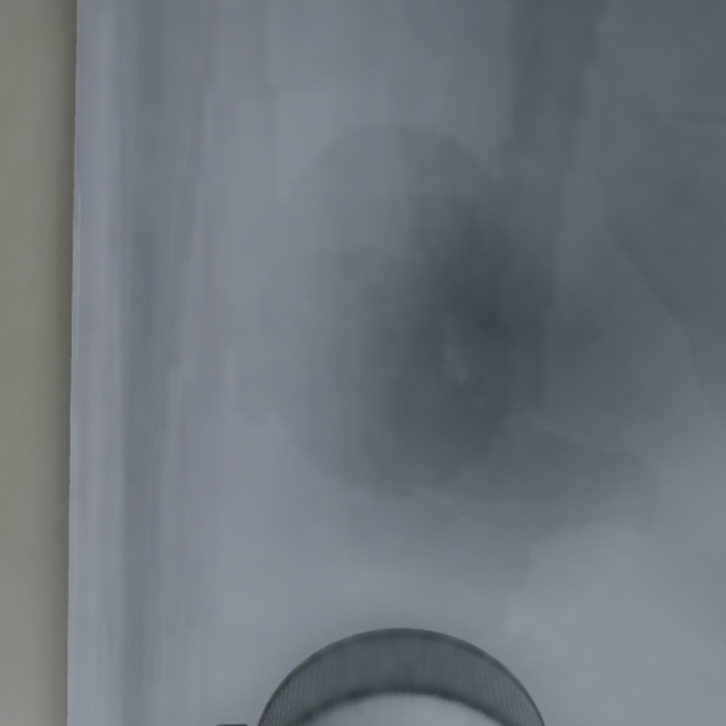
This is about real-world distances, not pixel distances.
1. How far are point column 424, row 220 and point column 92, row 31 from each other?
5.7 cm
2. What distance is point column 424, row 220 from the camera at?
13.5 cm
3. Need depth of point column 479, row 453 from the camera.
14.0 cm
